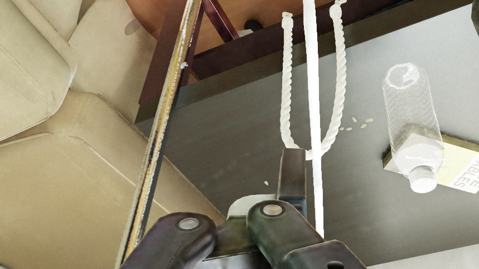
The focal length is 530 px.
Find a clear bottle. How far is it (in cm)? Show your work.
Position in the image: (415, 105)
Edges: (388, 123), (435, 115)
Apparent size = √((435 − 388)² + (123 − 115)²) = 48 px
Physical size ≈ 5.9 cm
Depth = focal length × physical size / apparent size = 530 × 5.9 / 48 = 65.1 cm
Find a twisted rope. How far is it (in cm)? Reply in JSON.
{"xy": [339, 94], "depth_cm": 65.7}
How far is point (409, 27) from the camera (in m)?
0.673
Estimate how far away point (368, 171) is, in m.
0.890
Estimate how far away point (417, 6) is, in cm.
68.6
